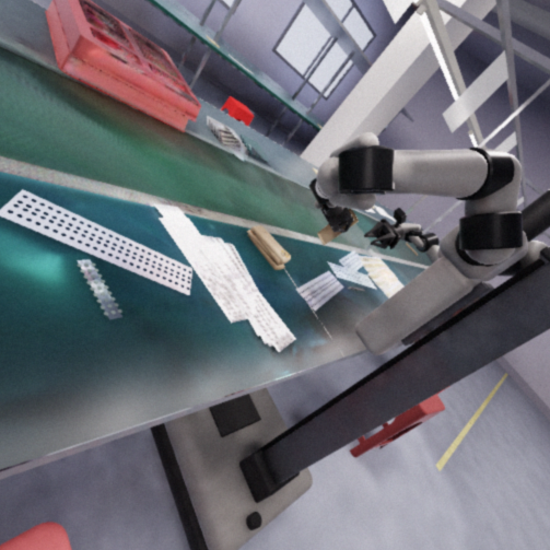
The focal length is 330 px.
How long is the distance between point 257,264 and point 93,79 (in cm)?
70.8

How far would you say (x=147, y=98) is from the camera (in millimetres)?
1030

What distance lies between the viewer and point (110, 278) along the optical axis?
51.6 centimetres

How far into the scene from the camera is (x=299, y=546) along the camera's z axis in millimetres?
1211

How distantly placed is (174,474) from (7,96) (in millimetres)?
1067

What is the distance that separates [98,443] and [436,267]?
0.686 m

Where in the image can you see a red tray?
[162,114]

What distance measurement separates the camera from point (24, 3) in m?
1.025

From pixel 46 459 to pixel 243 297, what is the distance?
425mm

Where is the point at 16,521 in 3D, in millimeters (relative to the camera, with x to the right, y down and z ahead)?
(-637, 607, 801)

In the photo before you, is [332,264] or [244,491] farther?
[332,264]

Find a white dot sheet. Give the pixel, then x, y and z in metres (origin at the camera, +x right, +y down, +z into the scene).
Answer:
(123, 249), at (-0.267, -0.044, 0.573)

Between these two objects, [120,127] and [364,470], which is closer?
[120,127]

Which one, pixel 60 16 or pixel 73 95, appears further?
pixel 60 16

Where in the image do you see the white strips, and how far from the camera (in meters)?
(195, 237), 0.742 meters

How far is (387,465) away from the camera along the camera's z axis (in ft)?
6.086

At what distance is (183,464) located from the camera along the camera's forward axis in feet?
3.251

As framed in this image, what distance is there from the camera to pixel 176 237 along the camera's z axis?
2.295 feet

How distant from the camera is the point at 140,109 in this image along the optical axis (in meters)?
1.039

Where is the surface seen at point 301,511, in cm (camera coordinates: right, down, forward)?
(10.6, 95.4, 131.4)
